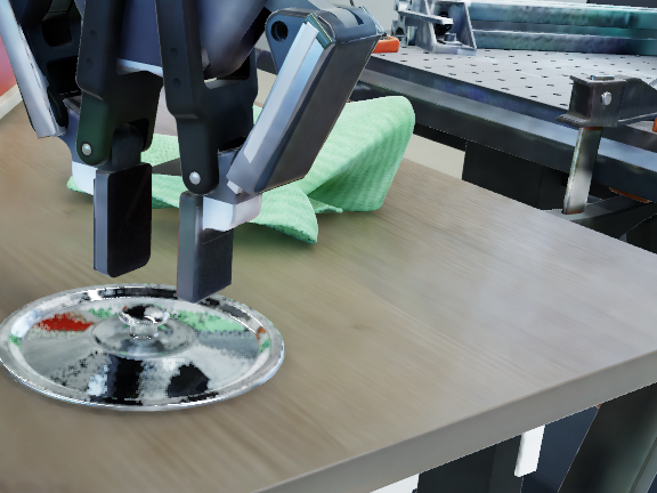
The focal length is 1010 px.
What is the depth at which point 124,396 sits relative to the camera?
12.35 inches

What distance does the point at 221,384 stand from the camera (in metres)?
0.33

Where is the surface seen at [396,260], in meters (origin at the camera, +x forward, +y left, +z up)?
(0.456, -0.031, -0.006)

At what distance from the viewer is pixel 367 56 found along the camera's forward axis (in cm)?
30.0

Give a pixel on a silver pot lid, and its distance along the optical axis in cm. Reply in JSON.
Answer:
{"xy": [74, 363], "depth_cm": 32.8}

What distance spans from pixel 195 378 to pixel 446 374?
88 mm

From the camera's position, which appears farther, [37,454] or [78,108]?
[78,108]

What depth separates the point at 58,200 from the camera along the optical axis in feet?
1.60

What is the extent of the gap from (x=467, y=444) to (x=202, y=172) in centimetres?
12.3

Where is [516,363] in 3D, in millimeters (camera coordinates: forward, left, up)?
(366, -68, -43)

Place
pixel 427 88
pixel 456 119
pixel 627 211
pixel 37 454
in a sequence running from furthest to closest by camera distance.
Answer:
1. pixel 427 88
2. pixel 456 119
3. pixel 627 211
4. pixel 37 454

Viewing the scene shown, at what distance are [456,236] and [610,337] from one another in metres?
0.12

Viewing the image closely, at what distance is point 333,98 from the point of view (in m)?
0.30

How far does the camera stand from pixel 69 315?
0.36 m

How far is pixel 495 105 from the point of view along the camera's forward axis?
27.18 inches

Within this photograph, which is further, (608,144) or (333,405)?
(608,144)

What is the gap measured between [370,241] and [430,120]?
229mm

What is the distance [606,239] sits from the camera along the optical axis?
0.52m
